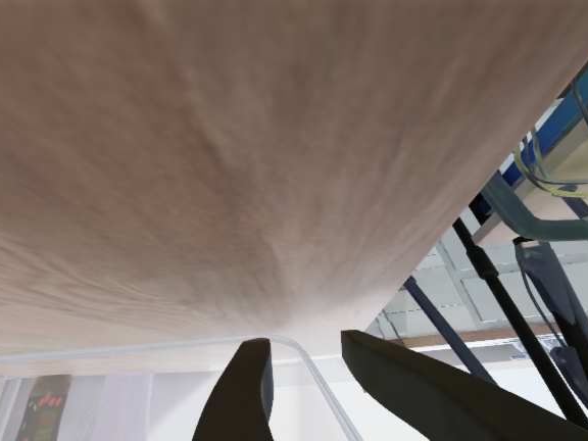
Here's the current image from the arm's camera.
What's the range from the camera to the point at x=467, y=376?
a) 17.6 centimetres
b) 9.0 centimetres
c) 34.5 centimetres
b)
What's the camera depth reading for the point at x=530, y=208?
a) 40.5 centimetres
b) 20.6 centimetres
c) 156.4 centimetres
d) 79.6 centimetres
a)
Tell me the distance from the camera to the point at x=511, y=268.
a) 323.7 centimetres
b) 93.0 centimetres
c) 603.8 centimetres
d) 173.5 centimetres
b)
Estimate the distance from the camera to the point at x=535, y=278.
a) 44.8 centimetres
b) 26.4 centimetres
a)
